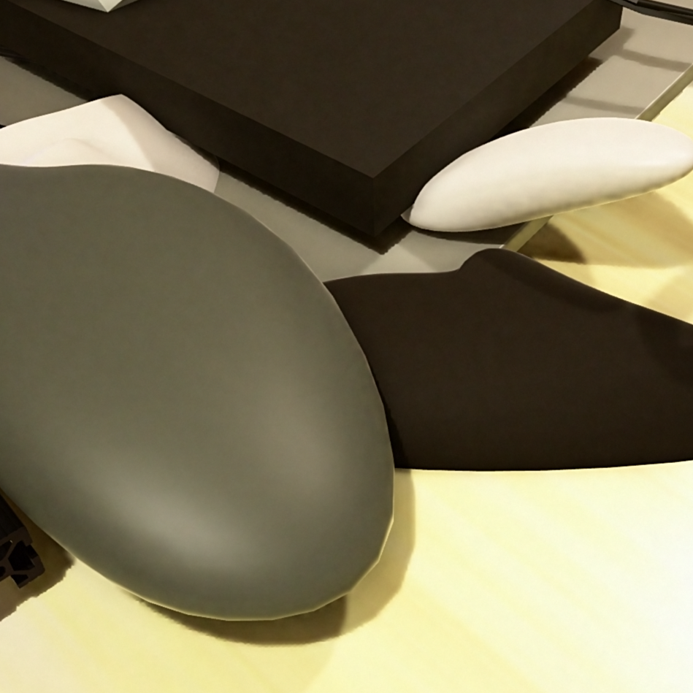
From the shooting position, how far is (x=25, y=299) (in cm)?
33.3

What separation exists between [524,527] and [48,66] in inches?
11.32

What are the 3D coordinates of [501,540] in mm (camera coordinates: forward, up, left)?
(340, -59, -47)

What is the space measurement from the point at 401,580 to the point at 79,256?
0.455ft

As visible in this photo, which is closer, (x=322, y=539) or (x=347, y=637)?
(x=322, y=539)

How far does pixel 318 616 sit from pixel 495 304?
12.0 cm

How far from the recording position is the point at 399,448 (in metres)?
0.357

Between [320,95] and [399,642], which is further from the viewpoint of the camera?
[320,95]

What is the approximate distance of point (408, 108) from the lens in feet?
1.338

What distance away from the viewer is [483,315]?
0.372 metres

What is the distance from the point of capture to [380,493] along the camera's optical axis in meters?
0.309

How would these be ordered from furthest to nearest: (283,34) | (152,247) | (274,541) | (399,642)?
(283,34) > (152,247) > (399,642) > (274,541)

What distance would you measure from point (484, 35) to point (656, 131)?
0.097 m

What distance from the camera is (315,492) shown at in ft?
0.984

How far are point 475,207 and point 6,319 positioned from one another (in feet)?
0.544

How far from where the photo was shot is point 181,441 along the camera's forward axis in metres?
0.302

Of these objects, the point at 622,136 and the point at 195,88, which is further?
the point at 195,88

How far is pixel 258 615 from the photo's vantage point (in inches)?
11.45

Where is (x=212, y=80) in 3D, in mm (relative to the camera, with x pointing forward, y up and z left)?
(424, 100, 50)

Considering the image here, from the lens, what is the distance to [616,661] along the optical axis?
0.311 metres

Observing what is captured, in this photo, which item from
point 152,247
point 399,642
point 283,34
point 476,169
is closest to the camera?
point 399,642

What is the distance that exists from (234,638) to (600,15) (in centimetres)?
29.7

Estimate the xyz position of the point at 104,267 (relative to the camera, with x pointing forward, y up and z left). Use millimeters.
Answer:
(342, 24, 74)
